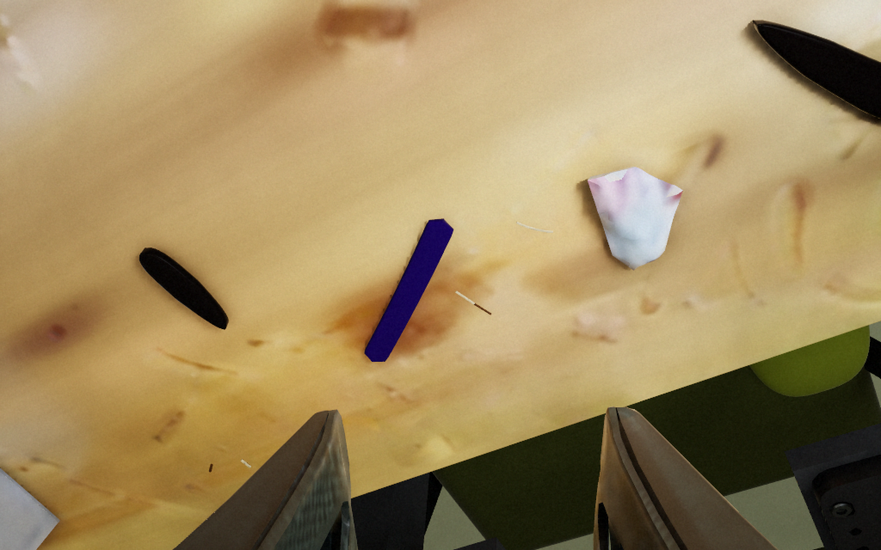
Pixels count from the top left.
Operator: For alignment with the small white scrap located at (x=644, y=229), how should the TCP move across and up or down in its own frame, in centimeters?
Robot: 7 cm to the right, then 5 cm down
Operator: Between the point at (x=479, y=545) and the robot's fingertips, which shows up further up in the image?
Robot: the robot's fingertips
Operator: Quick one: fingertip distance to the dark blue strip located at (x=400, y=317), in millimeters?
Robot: around 209 mm
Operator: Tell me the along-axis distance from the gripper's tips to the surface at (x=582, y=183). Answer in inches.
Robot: around 7 in
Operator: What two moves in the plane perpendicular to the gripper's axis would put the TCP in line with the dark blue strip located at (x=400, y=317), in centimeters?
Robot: 3 cm to the left, then 10 cm down
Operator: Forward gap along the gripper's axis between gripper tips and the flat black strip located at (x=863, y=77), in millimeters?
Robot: around 169 mm
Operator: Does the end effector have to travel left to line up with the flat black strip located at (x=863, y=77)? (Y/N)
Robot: N
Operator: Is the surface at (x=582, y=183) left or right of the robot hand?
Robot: right
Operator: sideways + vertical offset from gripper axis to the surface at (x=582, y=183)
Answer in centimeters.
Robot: 4 cm to the right, then 4 cm down
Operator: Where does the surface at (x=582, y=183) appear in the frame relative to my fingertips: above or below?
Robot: above
